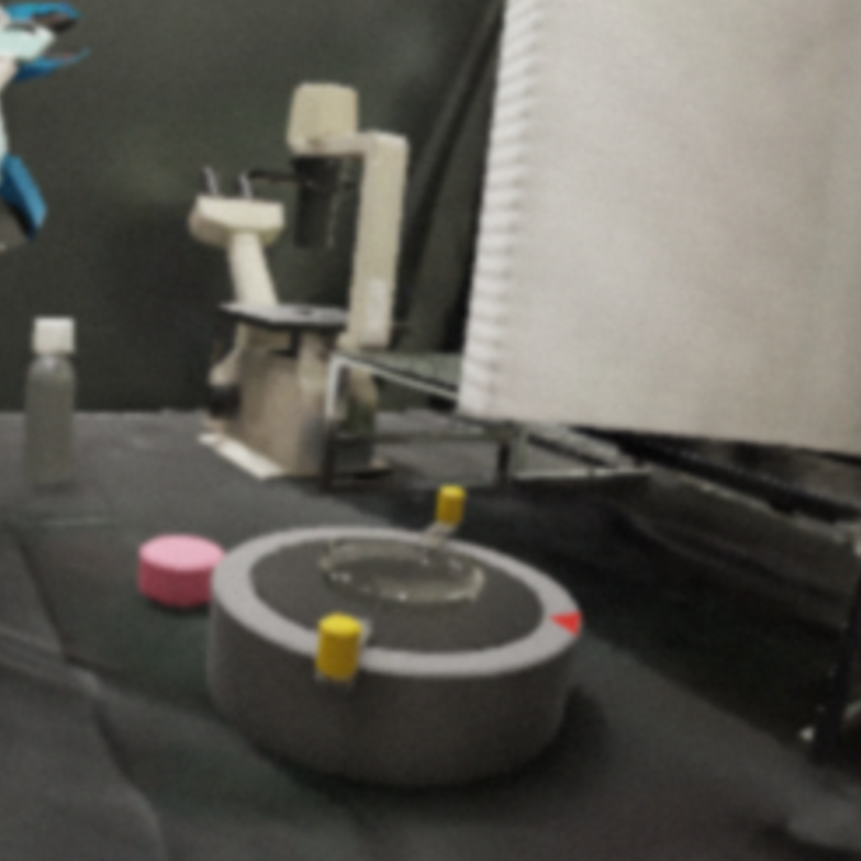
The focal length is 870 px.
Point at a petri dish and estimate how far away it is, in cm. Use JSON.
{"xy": [386, 572], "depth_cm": 51.8}
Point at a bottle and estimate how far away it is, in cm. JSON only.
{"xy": [47, 456], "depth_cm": 79.3}
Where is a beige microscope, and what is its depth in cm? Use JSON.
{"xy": [246, 400], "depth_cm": 102.4}
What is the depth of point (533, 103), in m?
0.254
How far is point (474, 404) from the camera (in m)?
0.291
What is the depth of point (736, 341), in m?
0.285
